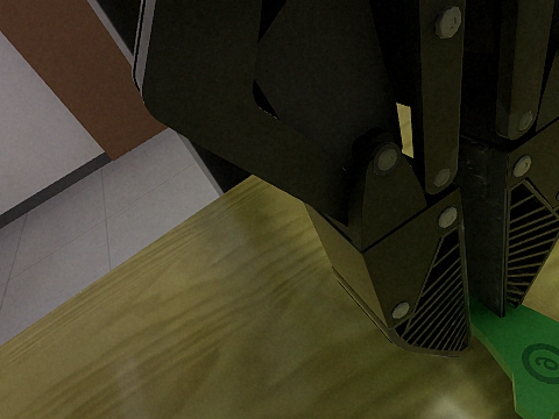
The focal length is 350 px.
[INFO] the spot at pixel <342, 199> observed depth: 2.5 inches
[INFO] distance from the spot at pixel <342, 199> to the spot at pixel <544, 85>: 1.7 inches
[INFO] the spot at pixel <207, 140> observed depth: 1.8 inches
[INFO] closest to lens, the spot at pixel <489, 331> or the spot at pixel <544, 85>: The spot at pixel <544, 85>
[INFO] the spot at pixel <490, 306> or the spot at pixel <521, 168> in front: The spot at pixel <521, 168>
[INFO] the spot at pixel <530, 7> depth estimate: 2.0 inches
